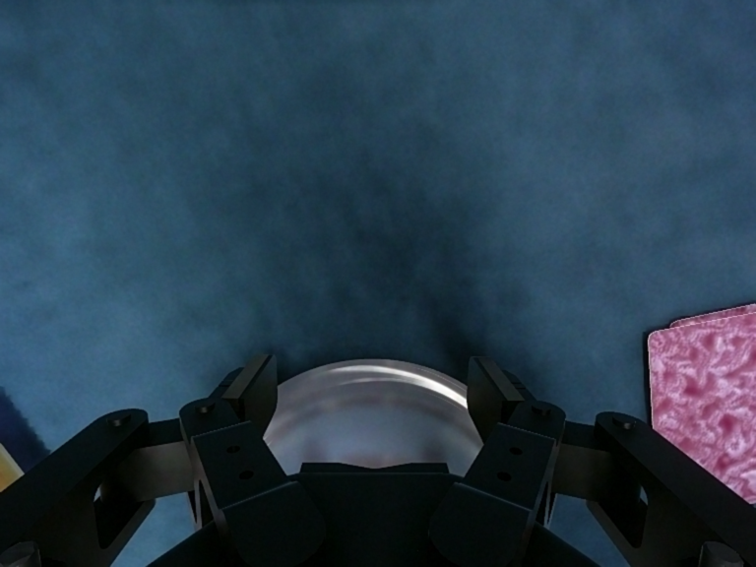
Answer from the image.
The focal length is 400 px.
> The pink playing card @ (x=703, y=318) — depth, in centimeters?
About 15.6 cm
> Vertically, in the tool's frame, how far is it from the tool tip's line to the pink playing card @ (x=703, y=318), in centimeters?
Up: 2.1 cm
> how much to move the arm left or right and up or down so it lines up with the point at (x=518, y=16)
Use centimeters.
Right: 4.9 cm, then up: 12.7 cm
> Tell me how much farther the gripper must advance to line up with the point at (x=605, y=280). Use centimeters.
About 0.9 cm
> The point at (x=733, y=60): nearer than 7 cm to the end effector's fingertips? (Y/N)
N
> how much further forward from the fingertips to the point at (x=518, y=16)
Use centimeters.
About 0.7 cm
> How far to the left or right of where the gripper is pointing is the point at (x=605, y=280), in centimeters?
Right: 9.0 cm
